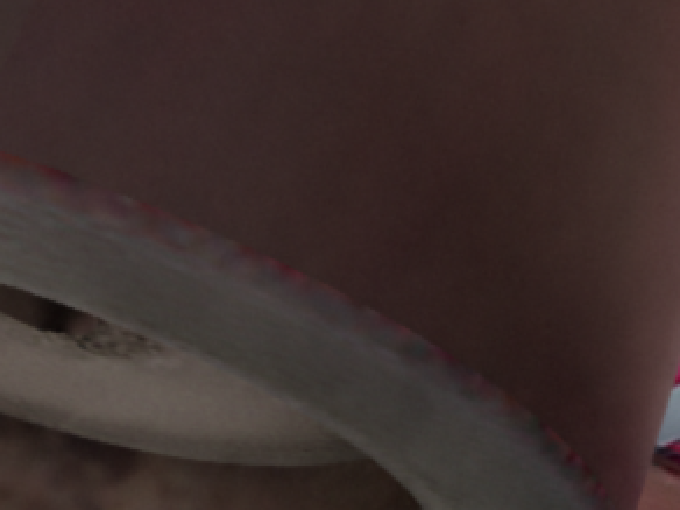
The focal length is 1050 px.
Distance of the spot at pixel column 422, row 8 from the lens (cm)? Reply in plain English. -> Relative to the camera, the spot at pixel column 422, row 8 sits at a depth of 7 cm.
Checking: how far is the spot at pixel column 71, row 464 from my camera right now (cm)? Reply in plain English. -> The camera sees the spot at pixel column 71, row 464 at a depth of 15 cm.
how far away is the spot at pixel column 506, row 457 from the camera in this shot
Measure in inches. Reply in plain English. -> From where the picture was taken, the spot at pixel column 506, row 457 is about 3 in away.
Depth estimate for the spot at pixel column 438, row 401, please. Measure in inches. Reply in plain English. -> The camera is separated from the spot at pixel column 438, row 401 by 3 in.
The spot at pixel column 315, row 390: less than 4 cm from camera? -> No
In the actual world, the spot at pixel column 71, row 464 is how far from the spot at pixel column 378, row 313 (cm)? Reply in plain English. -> Taking depth into account, the spot at pixel column 71, row 464 and the spot at pixel column 378, row 313 are 10 cm apart.
